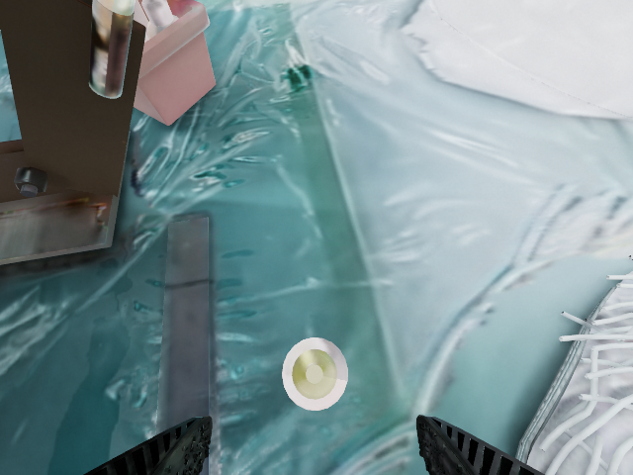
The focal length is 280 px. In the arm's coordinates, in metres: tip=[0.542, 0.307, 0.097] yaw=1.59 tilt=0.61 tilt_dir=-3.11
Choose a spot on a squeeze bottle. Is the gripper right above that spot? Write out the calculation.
Squeeze bottle: at (321, 377)
Where the gripper would land: (315, 398)
Offset right in the image: about 0.002 m
Offset up in the image: about 0.008 m
Image right, in the arm's axes = (cos(yaw), sin(yaw)) = (cos(1.59), sin(1.59)) = (-0.019, 1.000)
Image up, in the arm's axes = (-sin(yaw), cos(yaw)) = (-1.000, -0.019)
Move = offset right * image right + offset up * image up = 0.002 * (-0.019, 1.000) + 0.008 * (-1.000, -0.019) = (-0.008, 0.002) m
Target = tip + move = (0.542, 0.307) + (-0.008, 0.002) = (0.534, 0.309) m
Length of the move = sqrt((-0.008)^2 + 0.002^2) = 0.008 m
Lined up (within 0.02 m)? 0.008 < 0.02, so yes
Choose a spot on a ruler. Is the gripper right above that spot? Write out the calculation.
Ruler: at (181, 396)
Where the gripper would land: (315, 398)
Offset right in the image: about -0.100 m
Offset up in the image: about -0.008 m
Image right, in the arm's axes = (cos(yaw), sin(yaw)) = (cos(1.59), sin(1.59)) = (-0.019, 1.000)
Image up, in the arm's axes = (-sin(yaw), cos(yaw)) = (-1.000, -0.019)
Move = offset right * image right + offset up * image up = -0.100 * (-0.019, 1.000) + (-0.008) * (-1.000, -0.019) = (0.010, -0.100) m
Target = tip + move = (0.542, 0.307) + (0.010, -0.100) = (0.552, 0.207) m
Length of the move = sqrt(0.010^2 + (-0.100)^2) = 0.100 m
Lined up (within 0.02 m)? 0.100 >= 0.02, so no
